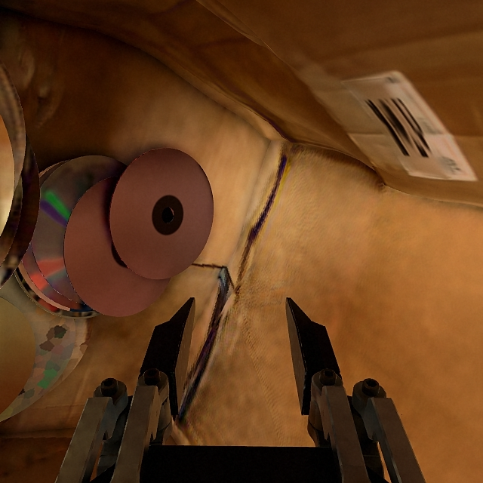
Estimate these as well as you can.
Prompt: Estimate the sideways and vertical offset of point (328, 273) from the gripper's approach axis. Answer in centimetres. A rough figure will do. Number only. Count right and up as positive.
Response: (8, -6)

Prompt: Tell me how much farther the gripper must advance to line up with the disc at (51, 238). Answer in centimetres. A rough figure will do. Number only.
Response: 10

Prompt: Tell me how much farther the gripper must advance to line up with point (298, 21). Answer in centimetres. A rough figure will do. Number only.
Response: 2

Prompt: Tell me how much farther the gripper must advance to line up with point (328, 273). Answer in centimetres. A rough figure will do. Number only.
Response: 14

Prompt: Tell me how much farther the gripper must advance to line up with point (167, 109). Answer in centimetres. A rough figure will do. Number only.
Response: 20

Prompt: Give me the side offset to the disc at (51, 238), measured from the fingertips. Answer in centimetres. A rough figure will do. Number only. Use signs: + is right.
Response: -14

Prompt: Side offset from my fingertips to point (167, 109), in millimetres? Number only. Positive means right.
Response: -64

